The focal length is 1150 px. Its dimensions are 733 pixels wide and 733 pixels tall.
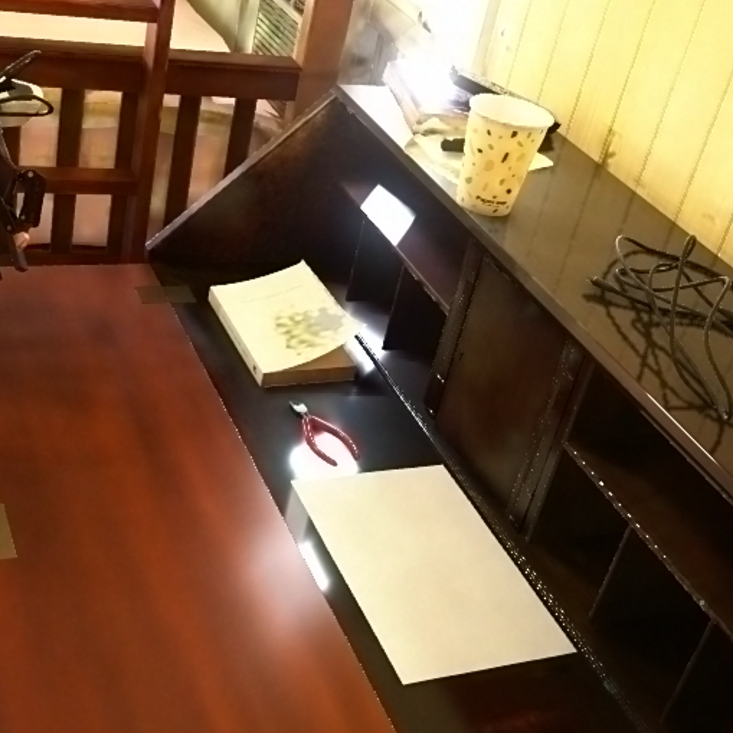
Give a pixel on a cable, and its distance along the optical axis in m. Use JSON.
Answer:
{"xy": [653, 291], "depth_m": 1.103}

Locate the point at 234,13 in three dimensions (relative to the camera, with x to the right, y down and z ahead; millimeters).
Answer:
(-302, -803, 2610)

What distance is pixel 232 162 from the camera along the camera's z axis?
2.06m

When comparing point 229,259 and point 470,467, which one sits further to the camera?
point 229,259

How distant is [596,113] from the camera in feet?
4.95

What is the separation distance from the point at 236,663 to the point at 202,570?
0.11 metres

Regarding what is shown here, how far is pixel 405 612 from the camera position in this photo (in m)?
1.08

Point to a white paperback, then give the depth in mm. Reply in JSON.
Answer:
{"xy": [274, 330], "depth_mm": 1405}

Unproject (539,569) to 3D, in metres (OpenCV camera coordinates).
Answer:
(0.173, 0.204, 1.166)

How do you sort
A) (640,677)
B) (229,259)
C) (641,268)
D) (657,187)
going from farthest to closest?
(229,259) → (657,187) → (641,268) → (640,677)

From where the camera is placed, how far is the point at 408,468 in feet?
4.16

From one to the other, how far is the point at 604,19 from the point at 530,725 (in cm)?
91.3

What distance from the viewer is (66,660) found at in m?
0.94

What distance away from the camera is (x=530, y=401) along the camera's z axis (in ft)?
3.88

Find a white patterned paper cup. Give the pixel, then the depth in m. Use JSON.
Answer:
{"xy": [504, 146], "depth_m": 1.204}

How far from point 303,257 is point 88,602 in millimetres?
745

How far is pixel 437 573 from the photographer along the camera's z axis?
3.716 ft

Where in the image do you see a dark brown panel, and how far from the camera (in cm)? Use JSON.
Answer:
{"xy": [503, 411], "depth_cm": 122.4}

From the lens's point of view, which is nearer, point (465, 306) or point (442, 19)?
point (465, 306)

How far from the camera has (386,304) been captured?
5.136ft

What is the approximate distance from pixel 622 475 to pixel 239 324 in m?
0.53

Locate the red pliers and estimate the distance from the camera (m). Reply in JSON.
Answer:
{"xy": [308, 435], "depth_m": 1.266}
